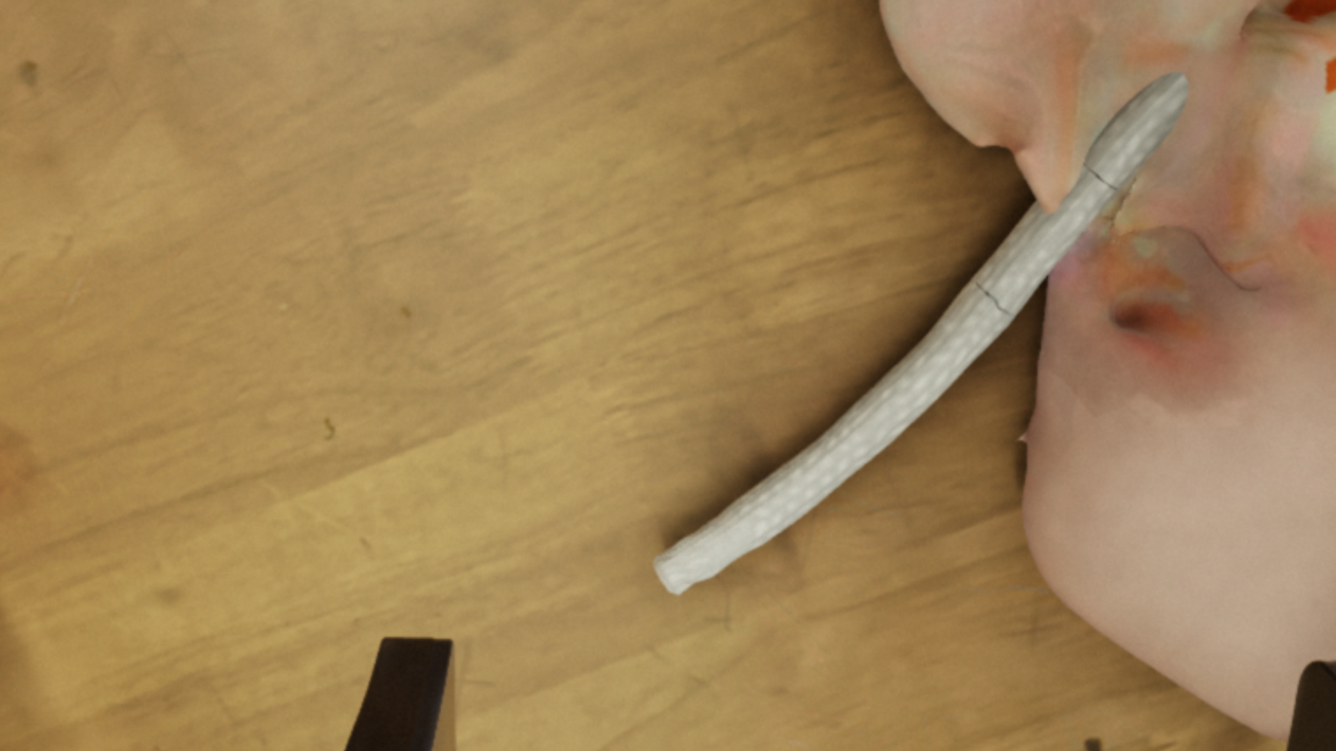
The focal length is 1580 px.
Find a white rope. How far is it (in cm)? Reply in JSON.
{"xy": [787, 485], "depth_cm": 39.1}
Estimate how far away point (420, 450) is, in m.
0.409
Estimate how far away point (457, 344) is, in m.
0.398
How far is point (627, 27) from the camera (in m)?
0.369
